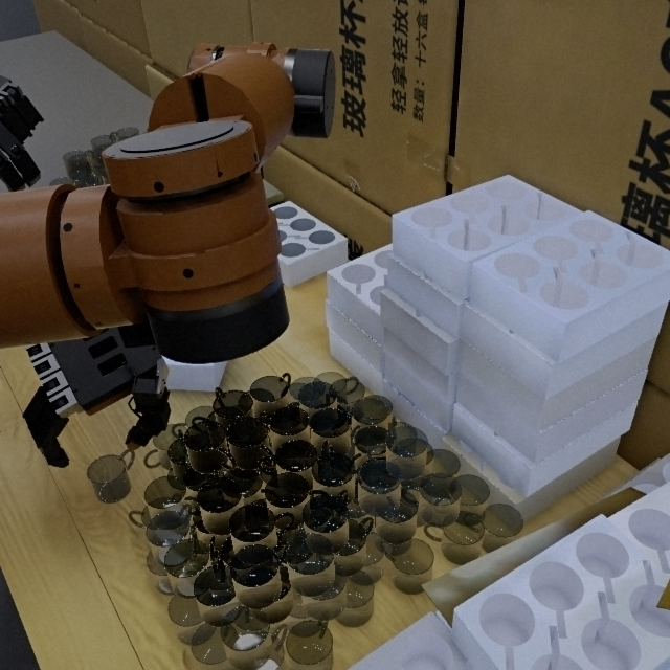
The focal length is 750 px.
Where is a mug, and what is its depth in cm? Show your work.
Location: (221, 493)
Endpoints: (206, 529), (230, 478)
Apparent size = √((230 - 206)² + (529 - 478)²) = 56 px
Physical size ≈ 6.7 cm
Depth = focal length · physical size / apparent size = 750 · 6.7 / 56 = 89.7 cm
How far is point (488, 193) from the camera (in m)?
1.079
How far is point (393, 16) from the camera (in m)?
1.193
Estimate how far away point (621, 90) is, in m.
0.901
